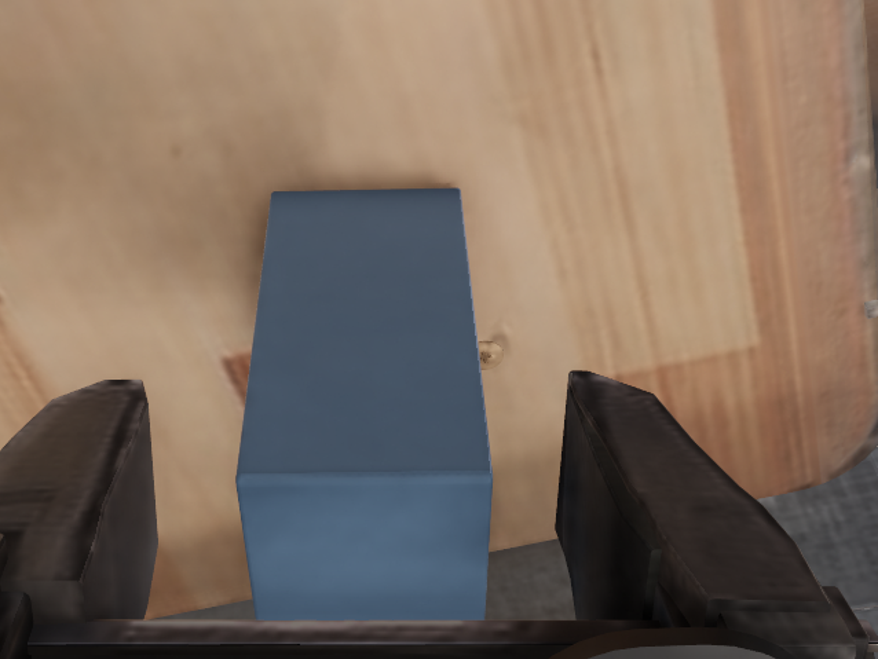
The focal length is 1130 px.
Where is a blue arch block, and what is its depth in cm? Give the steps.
Location: (398, 495)
Edge pixels: (245, 403), (484, 403)
Size in the image = 484 − 245 = 239 px
Physical size ≈ 3.0 cm
Depth = focal length × physical size / size in the image = 1130 × 3.0 / 239 = 14.2 cm
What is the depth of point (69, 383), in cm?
20.6
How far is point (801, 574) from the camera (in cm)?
10.2
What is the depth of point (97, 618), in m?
0.111
